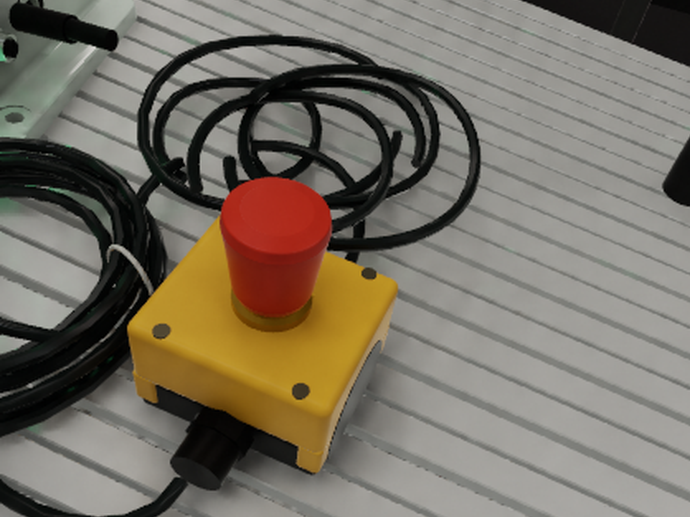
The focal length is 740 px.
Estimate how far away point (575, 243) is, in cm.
41.3
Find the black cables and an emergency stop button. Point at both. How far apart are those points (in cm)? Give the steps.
Black cables: pixel (335, 245), depth: about 31.7 cm
Emergency stop button: pixel (268, 294), depth: about 25.2 cm
Offset in the image plane: about 2.8 cm
Depth offset = 31.7 - 25.2 = 6.5 cm
Straight-line distance = sqrt(offset in the image plane^2 + depth offset^2) = sqrt(2.8^2 + 6.5^2) = 7.1 cm
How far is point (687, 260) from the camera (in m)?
0.42
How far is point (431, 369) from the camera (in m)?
0.34
